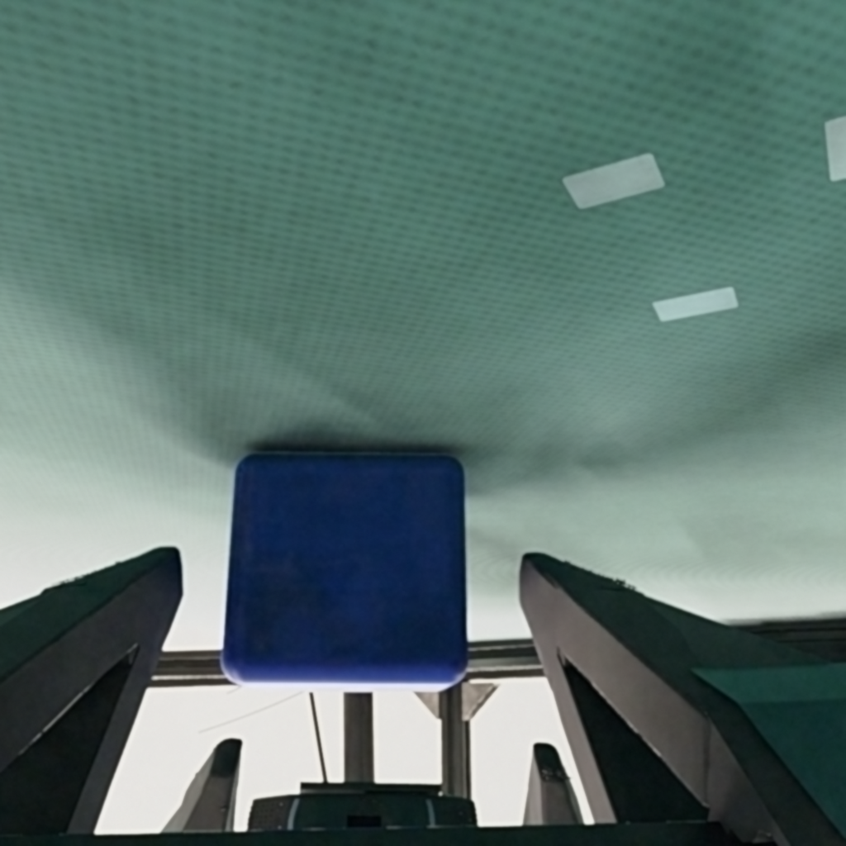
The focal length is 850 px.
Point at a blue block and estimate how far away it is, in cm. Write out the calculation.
Position in the image: (387, 544)
Opposite edges: (227, 571), (466, 571)
Size in pixels = 466 − 227 = 239 px
Actual size ≈ 4.0 cm
Depth = focal length × actual size ÷ size in pixels = 850 × 4.0 ÷ 239 = 14.2 cm
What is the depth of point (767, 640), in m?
0.109
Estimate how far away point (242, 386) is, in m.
0.122
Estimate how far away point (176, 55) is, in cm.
6.1
